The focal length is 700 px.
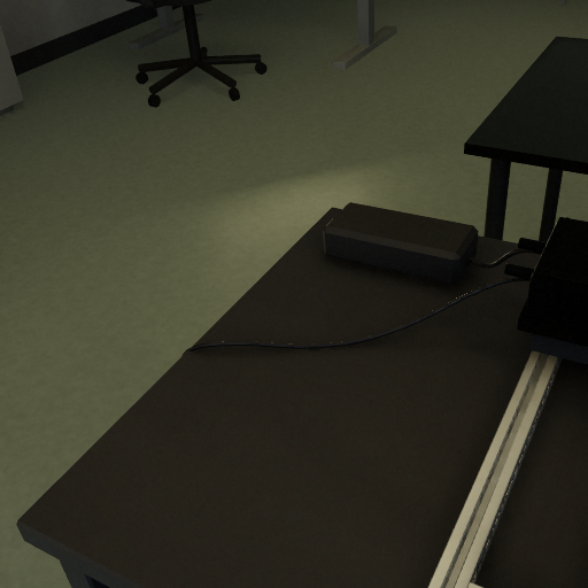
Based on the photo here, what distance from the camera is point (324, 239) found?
0.695m

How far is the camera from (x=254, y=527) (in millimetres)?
450

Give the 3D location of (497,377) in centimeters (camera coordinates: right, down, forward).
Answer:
(15.8, 6.5, 54.6)

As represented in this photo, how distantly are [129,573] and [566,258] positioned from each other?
1.199 ft

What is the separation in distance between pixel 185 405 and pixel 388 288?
22.3 cm

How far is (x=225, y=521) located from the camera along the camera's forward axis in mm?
456

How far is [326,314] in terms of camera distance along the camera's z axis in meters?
0.629

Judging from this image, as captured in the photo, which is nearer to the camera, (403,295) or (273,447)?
(273,447)

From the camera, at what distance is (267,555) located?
1.422 ft

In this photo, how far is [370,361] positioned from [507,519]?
0.174 m

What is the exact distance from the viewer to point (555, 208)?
1.666 meters

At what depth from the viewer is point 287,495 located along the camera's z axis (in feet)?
1.539

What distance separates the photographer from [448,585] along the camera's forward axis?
15.59 inches

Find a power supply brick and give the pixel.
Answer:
[415, 254]

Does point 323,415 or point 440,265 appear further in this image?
point 440,265

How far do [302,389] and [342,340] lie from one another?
6.8 cm

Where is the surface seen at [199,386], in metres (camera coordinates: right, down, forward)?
(-0.076, 0.074, 0.564)

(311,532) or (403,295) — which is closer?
(311,532)
